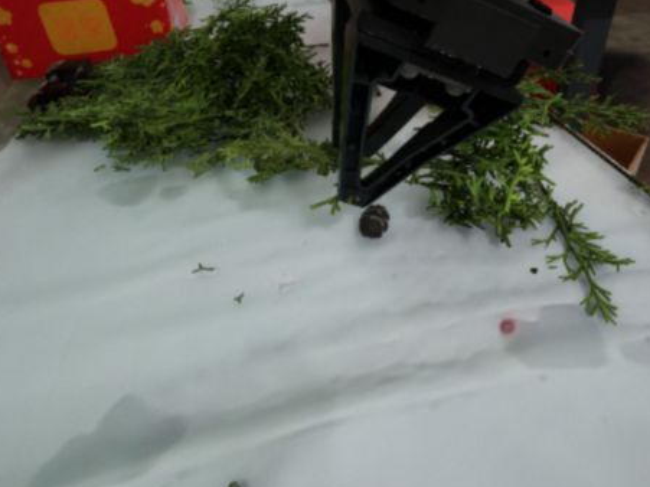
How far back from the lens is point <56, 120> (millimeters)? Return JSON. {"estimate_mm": 418}
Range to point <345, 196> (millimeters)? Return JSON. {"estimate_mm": 234}
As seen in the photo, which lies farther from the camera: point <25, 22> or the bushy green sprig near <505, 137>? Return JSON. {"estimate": "point <25, 22>"}
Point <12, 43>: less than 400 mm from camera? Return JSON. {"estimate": false}
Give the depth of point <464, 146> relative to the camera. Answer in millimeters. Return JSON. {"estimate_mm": 309}
